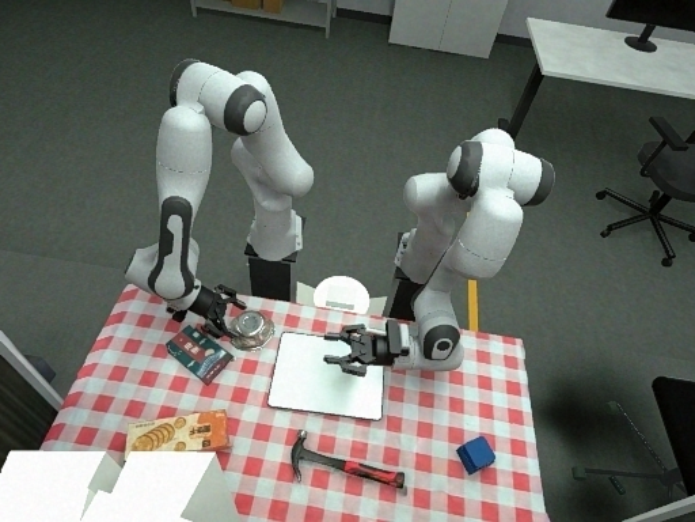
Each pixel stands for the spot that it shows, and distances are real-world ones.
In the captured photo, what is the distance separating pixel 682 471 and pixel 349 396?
45.08 inches

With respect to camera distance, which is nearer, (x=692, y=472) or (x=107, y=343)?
(x=107, y=343)

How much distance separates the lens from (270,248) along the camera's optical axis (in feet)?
4.76

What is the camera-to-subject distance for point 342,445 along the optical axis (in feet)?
3.73

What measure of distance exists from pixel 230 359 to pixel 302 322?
23.0 cm

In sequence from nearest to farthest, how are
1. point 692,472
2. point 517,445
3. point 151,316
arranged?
point 517,445 → point 151,316 → point 692,472

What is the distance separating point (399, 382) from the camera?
1.26 metres

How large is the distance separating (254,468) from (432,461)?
17.12 inches

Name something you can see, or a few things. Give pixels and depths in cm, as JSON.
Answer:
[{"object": "blue box", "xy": [468, 453], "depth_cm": 109.9}]

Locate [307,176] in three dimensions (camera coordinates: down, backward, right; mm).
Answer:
(-226, -1214, -107)

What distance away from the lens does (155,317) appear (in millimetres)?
1310

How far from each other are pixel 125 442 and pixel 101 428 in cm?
7.2

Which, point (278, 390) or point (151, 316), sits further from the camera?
point (151, 316)

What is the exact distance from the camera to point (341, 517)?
1.03 m

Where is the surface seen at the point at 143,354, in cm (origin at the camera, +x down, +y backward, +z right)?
(25.2, -123.5, -55.3)

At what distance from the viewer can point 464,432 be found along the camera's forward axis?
3.897 ft

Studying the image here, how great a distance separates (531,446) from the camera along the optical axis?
3.879 ft

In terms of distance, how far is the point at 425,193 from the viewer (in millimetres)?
1210
